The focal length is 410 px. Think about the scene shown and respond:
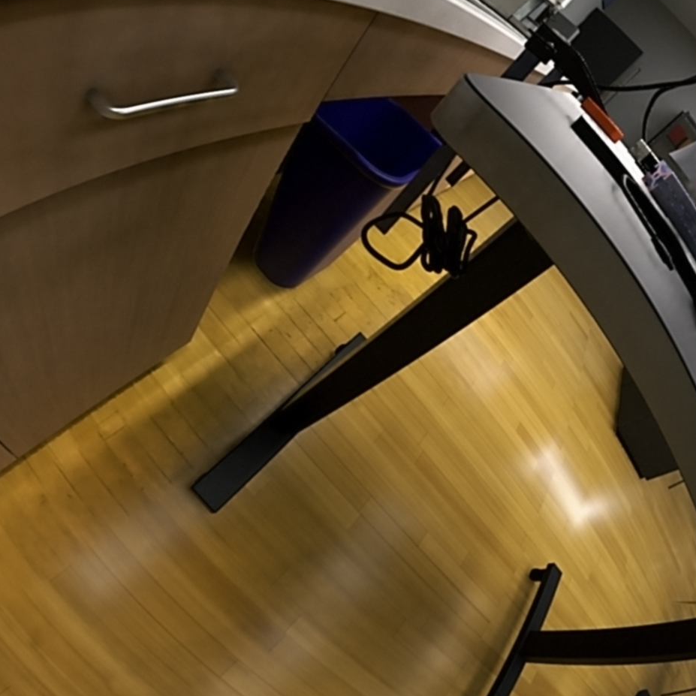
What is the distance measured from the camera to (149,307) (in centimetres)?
52.6

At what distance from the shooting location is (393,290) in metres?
1.396

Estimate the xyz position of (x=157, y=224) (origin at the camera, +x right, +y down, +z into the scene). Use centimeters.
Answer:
(-19.0, -12.4, 37.2)

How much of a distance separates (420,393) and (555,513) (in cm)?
77.8

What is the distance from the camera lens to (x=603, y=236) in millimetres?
127

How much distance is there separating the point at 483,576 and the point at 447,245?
1.139 metres

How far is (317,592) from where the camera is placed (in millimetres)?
828

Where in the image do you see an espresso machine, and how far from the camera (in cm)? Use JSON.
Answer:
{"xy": [510, 4], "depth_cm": 116.9}

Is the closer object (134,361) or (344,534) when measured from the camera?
(134,361)

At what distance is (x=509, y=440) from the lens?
139.2 cm

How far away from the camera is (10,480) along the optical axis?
1.920 feet

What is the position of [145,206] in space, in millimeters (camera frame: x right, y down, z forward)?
(-182, -130, 329)

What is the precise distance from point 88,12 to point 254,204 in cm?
38.2

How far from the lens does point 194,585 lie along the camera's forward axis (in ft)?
2.303

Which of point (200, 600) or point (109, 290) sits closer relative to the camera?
point (109, 290)

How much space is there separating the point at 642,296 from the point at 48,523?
0.898 metres

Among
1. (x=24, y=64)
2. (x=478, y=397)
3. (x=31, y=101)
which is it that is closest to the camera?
(x=24, y=64)

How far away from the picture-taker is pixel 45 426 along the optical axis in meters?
0.550
